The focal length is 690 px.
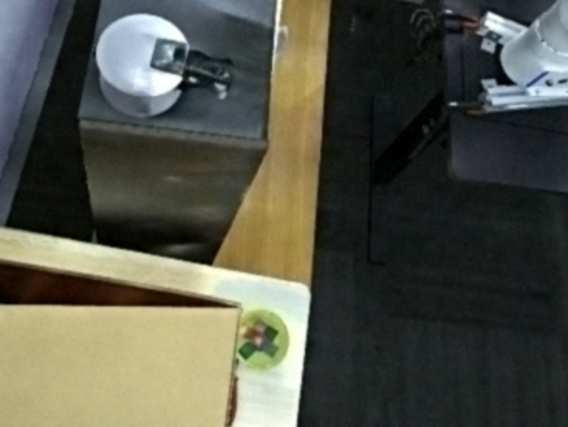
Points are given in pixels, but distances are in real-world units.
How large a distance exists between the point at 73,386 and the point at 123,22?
0.56 metres

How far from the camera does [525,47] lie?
1.59 m

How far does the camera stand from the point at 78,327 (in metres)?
1.11

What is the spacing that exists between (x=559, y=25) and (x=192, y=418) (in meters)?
1.09

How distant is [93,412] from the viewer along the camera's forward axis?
108.5 centimetres

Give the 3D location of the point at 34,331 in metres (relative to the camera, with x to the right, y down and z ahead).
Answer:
(-0.396, 0.186, 1.099)

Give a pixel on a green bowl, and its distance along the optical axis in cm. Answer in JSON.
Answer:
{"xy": [276, 322], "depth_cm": 149.2}

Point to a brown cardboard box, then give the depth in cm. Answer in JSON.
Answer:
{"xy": [99, 396], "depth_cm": 109.3}

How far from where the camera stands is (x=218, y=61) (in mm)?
967

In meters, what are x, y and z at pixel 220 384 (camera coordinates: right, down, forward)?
(-0.103, 0.269, 1.137)

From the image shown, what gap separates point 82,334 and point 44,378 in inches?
3.31

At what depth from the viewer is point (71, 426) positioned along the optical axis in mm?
1073

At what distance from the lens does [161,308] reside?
3.776 ft

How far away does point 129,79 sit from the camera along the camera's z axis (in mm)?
930

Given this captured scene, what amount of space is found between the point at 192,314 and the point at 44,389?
0.25 meters

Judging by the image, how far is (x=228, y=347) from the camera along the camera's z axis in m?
1.16
